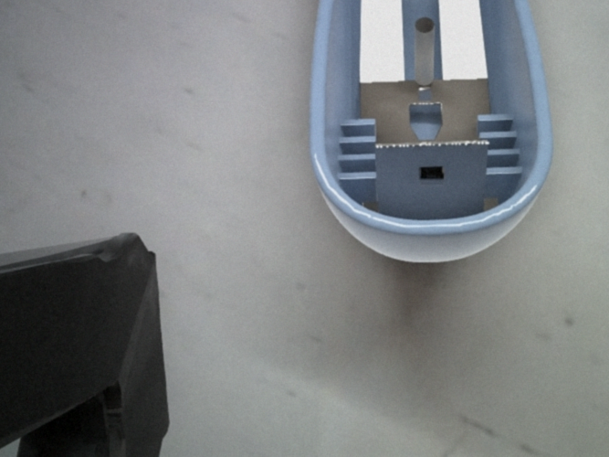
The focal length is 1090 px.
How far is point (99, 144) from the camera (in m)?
0.157
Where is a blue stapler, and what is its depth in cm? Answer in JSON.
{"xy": [439, 101], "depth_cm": 13.6}
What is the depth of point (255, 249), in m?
0.156
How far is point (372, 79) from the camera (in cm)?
13.8
